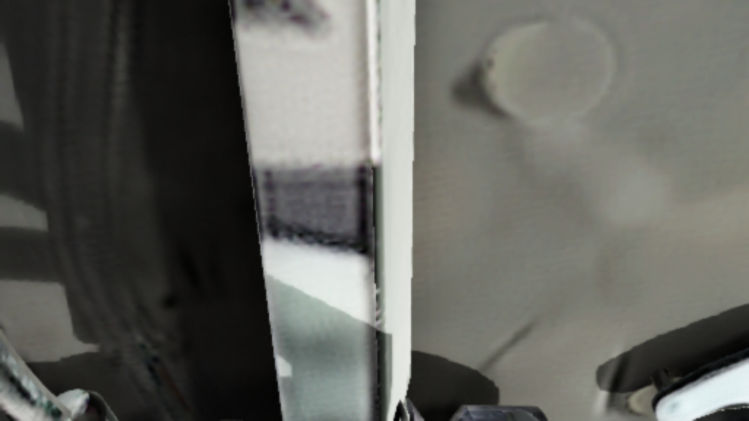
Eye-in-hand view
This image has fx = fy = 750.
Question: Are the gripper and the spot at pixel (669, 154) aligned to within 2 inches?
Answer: Nope

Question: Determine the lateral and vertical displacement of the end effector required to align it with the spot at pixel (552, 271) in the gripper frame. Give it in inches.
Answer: Right 1.3 inches / up 0.6 inches

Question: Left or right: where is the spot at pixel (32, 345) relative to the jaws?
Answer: Left

